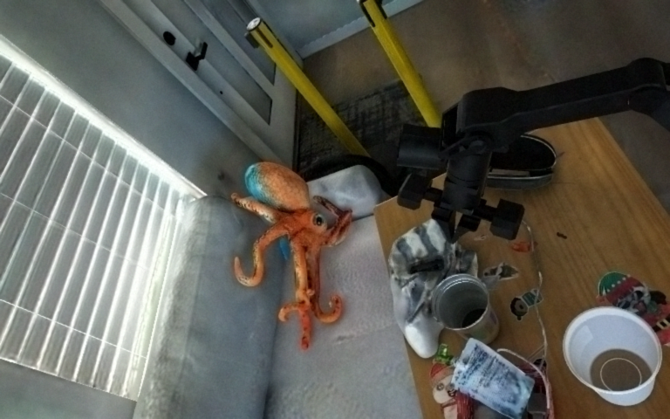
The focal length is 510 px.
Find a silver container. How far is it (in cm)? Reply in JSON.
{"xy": [448, 307], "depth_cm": 88.9}
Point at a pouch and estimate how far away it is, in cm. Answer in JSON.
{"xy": [480, 369], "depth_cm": 78.1}
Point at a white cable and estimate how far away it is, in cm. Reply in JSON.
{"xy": [542, 361], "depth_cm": 74.6}
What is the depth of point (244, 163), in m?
2.457
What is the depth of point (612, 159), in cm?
95.1
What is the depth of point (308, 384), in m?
1.633
